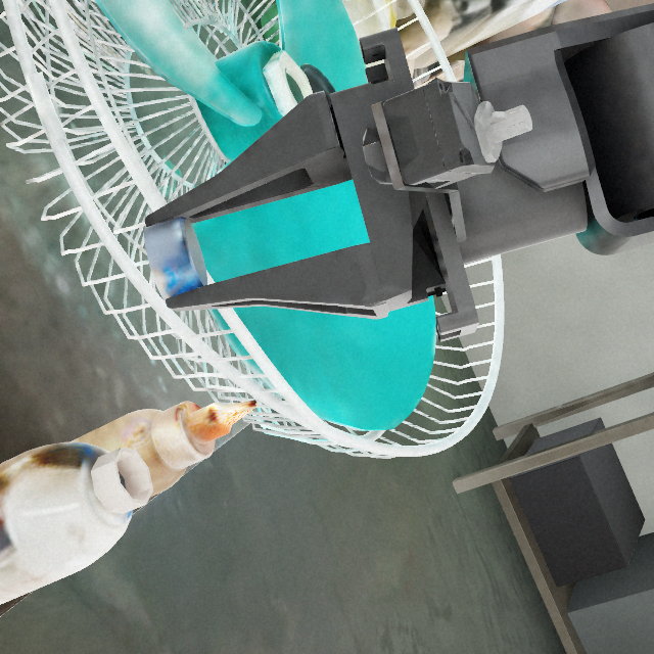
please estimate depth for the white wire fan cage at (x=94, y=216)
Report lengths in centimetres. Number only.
60.3
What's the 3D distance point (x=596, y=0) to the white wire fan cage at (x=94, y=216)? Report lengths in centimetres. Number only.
117.0
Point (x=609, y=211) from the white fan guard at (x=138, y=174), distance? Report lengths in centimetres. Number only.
20.2
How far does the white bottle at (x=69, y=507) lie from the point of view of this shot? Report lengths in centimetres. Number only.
50.9
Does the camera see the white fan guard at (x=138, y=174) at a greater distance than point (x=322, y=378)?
no
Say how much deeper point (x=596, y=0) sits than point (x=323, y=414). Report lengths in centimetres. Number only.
94.2
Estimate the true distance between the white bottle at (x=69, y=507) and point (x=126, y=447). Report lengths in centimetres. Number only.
7.7
